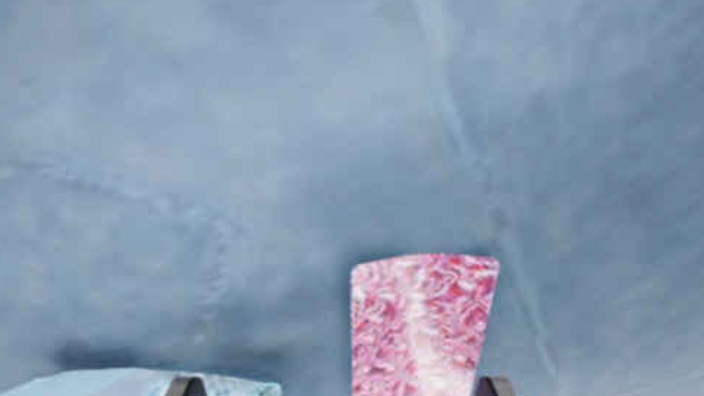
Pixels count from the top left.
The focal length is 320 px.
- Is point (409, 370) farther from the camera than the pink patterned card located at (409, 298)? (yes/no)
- Yes
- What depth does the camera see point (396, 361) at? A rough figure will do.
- 6 in
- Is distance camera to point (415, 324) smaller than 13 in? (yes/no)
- Yes
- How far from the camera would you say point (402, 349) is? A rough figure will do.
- 6 in
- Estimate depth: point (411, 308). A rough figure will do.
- 5 in
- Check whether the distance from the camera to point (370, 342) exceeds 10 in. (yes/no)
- No
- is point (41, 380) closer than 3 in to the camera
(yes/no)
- No
